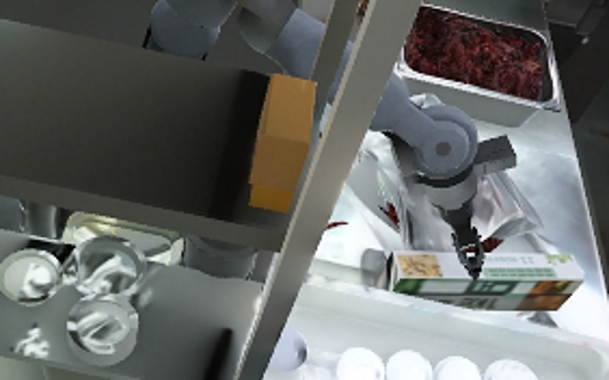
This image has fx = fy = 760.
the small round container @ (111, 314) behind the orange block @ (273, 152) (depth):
26.5 centimeters
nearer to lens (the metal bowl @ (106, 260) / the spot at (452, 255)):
the metal bowl @ (106, 260)
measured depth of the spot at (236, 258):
102.1 centimeters
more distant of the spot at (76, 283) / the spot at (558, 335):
the spot at (558, 335)
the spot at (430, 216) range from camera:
129.1 centimeters
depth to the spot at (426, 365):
115.1 centimeters
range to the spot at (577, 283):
129.4 centimeters
